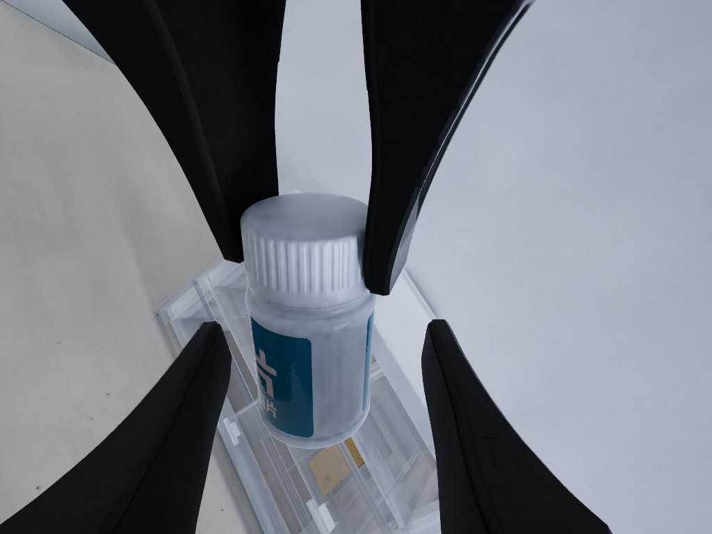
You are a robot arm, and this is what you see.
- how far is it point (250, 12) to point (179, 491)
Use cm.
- Approx. 11.9 cm.
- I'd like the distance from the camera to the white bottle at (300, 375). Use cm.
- Approx. 10.6 cm.
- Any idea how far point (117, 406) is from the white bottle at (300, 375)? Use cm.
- Approx. 35.7 cm.
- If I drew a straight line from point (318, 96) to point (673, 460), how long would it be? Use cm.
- Approx. 72.7 cm.
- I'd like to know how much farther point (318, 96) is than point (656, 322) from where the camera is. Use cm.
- Approx. 20.6 cm.
